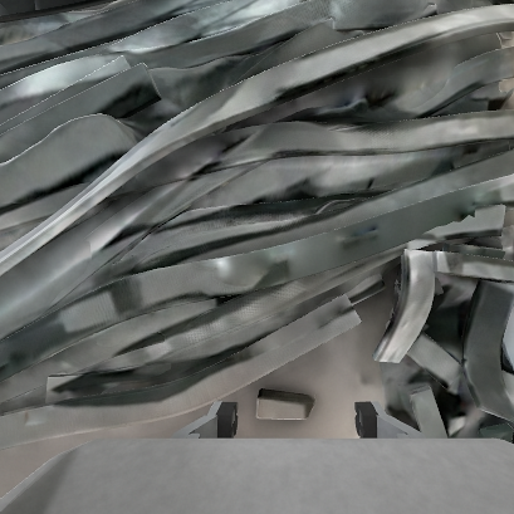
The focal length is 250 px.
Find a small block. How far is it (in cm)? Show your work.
Pixel: (284, 406)
Endpoints: (256, 403), (312, 408)
Span in the image = sqrt((312 - 256)^2 + (408 - 403)^2) = 56 px
Physical span ≈ 5.7 cm
Distance = focal length * physical span / span in the image = 250 * 5.7 / 56 = 25.4 cm
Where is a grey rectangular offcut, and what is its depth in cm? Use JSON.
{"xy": [483, 268], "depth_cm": 21.9}
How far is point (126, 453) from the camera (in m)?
0.101
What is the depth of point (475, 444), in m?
0.107
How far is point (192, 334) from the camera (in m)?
0.240
